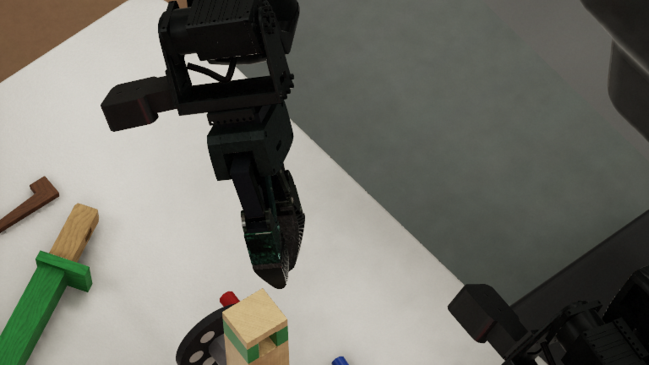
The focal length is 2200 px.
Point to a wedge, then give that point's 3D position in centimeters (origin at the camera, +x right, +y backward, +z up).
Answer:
(40, 196), at (-30.1, -233.8, -1.5)

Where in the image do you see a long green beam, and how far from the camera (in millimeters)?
[68,252], 2277 millimeters

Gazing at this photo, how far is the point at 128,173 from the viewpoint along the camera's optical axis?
2364 mm

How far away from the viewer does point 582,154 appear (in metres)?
3.31

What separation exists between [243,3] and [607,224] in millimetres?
1421

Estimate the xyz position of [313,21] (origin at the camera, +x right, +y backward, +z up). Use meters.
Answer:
(-0.018, -3.455, 0.253)

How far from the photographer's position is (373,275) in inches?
90.17

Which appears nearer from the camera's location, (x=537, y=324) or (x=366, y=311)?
(x=366, y=311)

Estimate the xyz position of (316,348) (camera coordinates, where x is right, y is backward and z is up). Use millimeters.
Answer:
(-8, -2242, -169)

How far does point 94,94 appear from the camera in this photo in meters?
2.42

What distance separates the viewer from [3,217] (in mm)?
2324

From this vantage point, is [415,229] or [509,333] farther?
[415,229]

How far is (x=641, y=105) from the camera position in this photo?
2.05 m

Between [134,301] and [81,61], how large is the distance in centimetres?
32.0

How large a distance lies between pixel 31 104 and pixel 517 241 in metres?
1.03

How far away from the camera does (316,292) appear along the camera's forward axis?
7.476 feet

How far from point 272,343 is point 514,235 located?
128.4 centimetres

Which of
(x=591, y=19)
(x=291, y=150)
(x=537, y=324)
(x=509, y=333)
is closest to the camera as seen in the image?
(x=509, y=333)

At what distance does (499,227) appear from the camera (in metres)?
3.24
